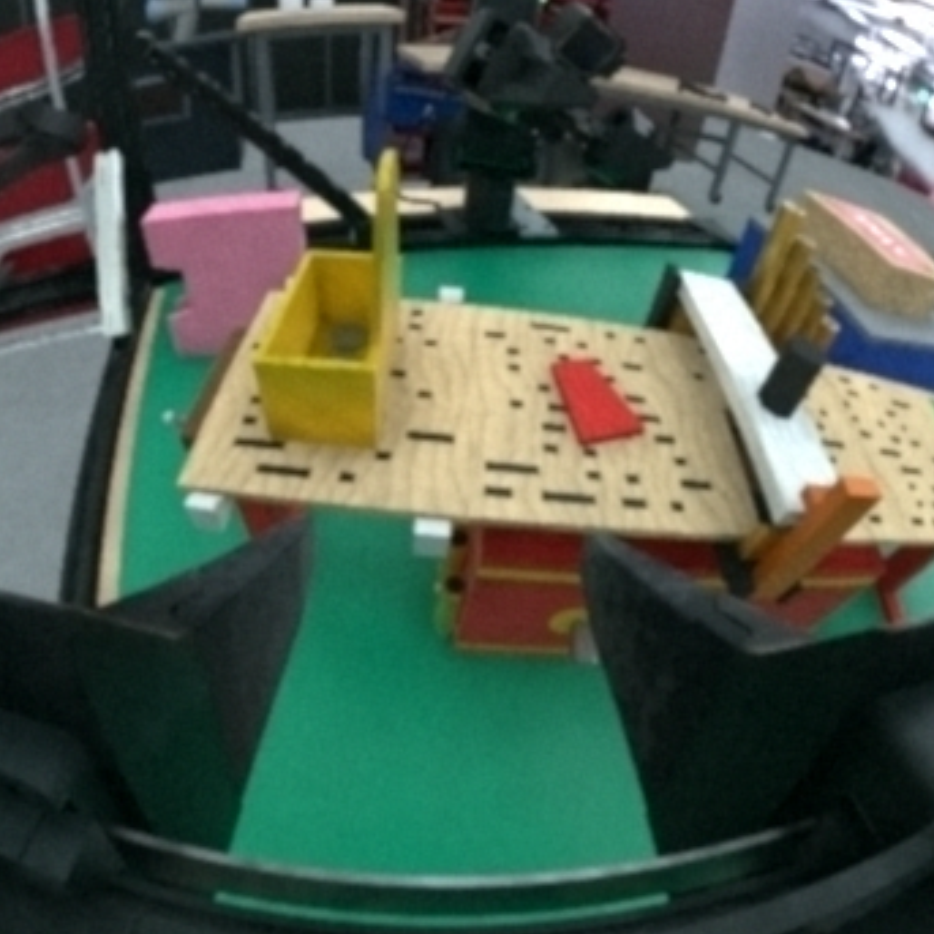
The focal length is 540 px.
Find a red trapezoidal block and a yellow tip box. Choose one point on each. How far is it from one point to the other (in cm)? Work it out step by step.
Red trapezoidal block: at (575, 388), depth ≈ 19.1 cm
Yellow tip box: at (298, 333), depth ≈ 18.3 cm
Offset in the image plane ≈ 10.2 cm
Depth offset = 19.1 - 18.3 = 0.8 cm
Straight-line distance = sqrt(offset in the image plane^2 + depth offset^2) = sqrt(10.2^2 + 0.8^2) = 10.2 cm
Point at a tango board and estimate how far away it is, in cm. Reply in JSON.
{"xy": [845, 273], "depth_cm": 29.4}
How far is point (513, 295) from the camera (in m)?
0.497
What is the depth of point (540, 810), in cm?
21.7
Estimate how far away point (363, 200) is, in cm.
64.4
